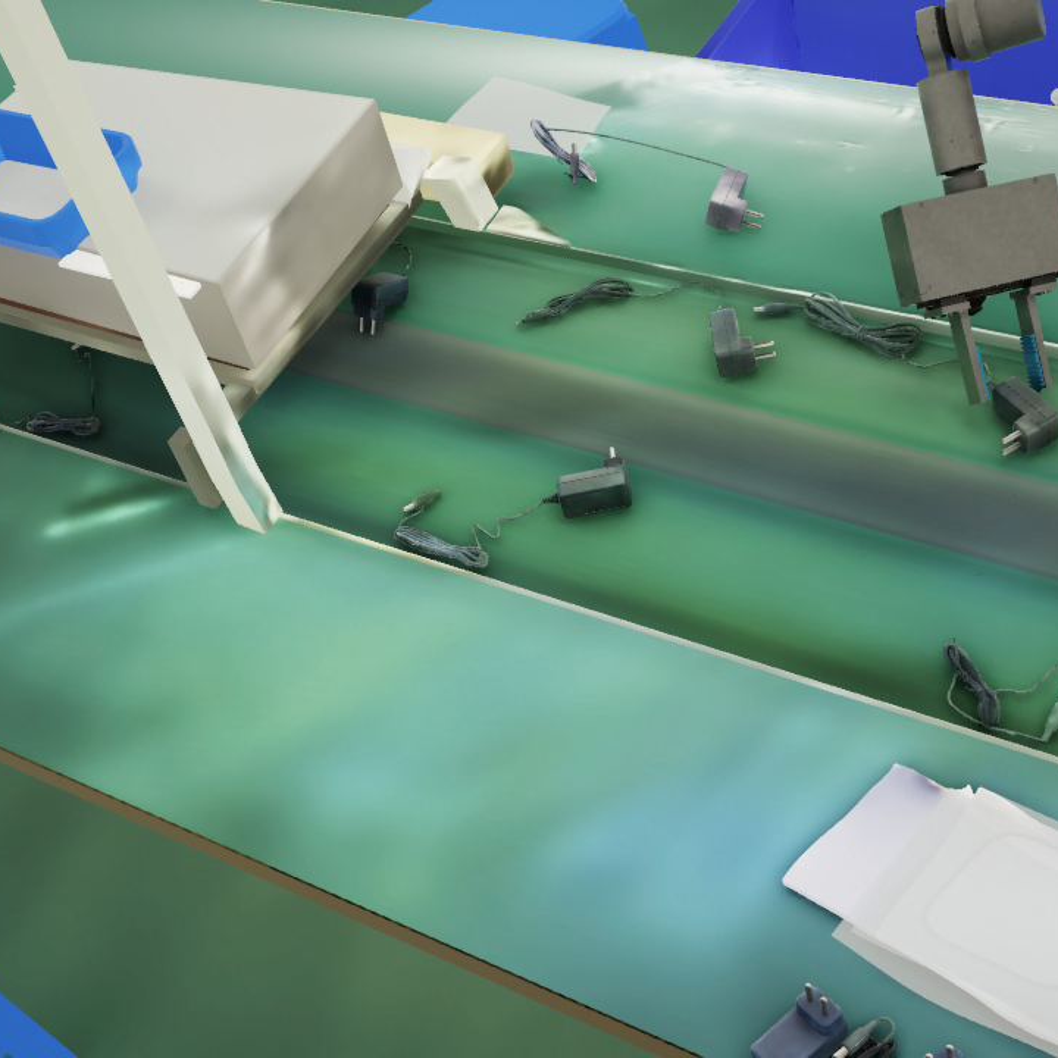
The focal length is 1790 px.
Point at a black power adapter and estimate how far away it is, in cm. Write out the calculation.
Pixel: (1044, 428)
Endpoints: (1020, 379), (1033, 450)
Size in the image = √((1033 − 1020)² + (450 − 379)²) = 72 px
Physical size ≈ 6.5 cm
Distance from the camera = focal length × physical size / size in the image = 1790 × 6.5 / 72 = 161.6 cm
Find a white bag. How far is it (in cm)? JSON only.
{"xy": [1038, 891], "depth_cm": 121.8}
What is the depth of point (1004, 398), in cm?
152.5
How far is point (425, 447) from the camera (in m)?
1.696
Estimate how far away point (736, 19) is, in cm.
216.5
